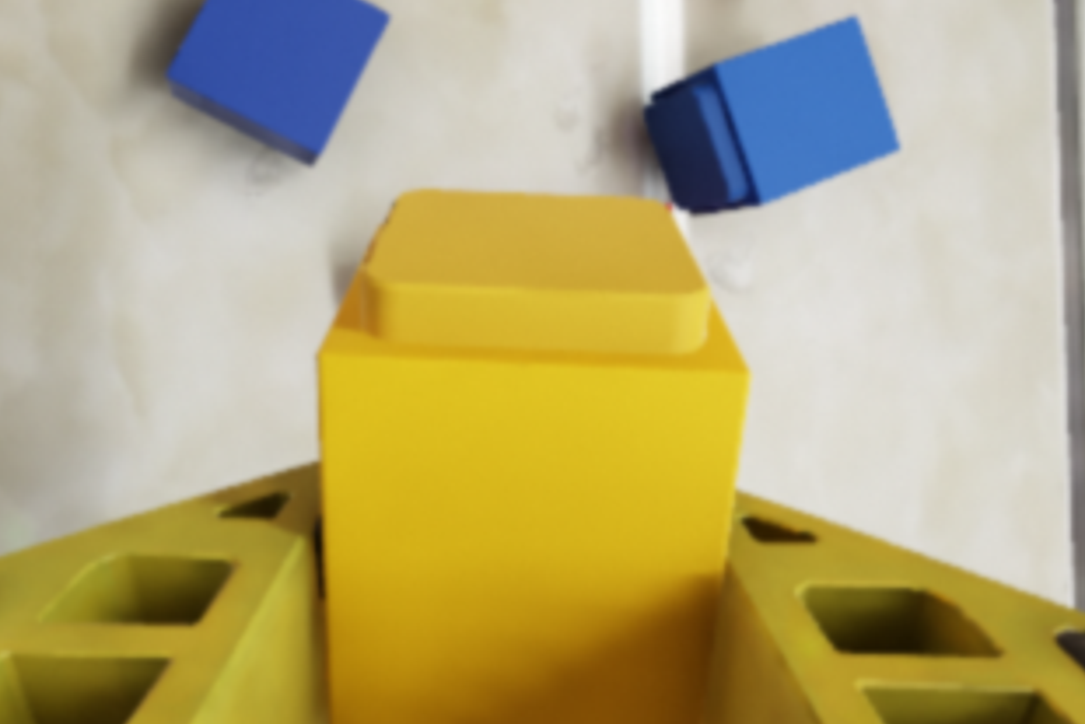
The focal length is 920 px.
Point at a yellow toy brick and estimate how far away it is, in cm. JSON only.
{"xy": [614, 435], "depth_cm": 6.9}
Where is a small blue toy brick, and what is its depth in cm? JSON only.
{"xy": [267, 29], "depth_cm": 17.6}
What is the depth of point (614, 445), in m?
0.07
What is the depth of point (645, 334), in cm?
6.8
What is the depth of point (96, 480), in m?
0.19
